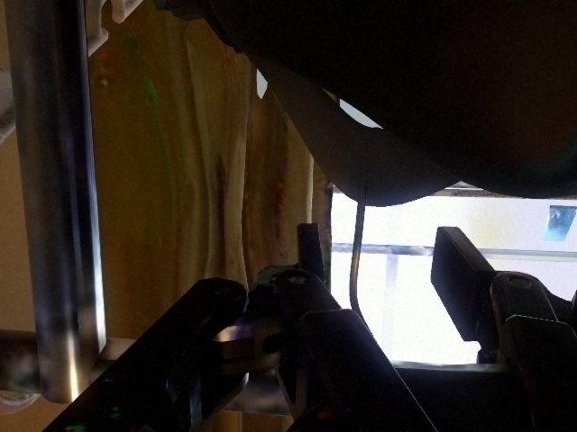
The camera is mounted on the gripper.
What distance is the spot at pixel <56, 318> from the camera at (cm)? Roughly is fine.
Roughly 16 centimeters.

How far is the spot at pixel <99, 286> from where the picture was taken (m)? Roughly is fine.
Around 0.17 meters.

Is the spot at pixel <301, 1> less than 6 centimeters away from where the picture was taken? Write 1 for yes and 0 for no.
0

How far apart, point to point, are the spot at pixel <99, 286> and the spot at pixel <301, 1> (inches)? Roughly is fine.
Best guess: 5 inches.

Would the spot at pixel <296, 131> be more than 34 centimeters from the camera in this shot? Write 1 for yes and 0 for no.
1

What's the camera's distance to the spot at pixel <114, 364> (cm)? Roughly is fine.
It's 9 centimeters away.

